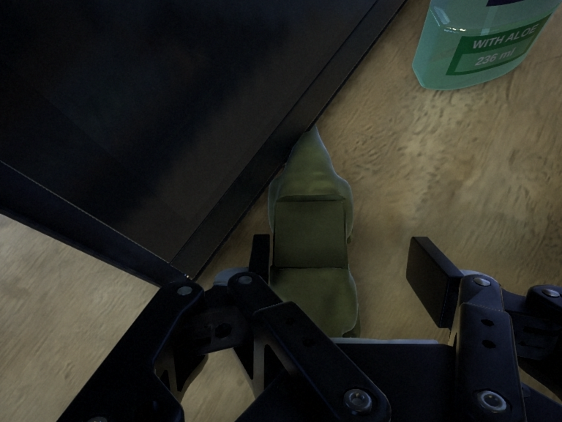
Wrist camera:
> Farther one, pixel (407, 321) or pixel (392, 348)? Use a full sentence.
When pixel (407, 321) and pixel (392, 348) are compared by camera distance, the farther is pixel (407, 321).
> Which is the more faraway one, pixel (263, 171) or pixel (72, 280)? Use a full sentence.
Of pixel (263, 171) and pixel (72, 280), the more distant from the viewpoint is pixel (72, 280).
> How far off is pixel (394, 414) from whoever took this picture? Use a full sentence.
From the lens, pixel (394, 414) is about 7.5cm away.
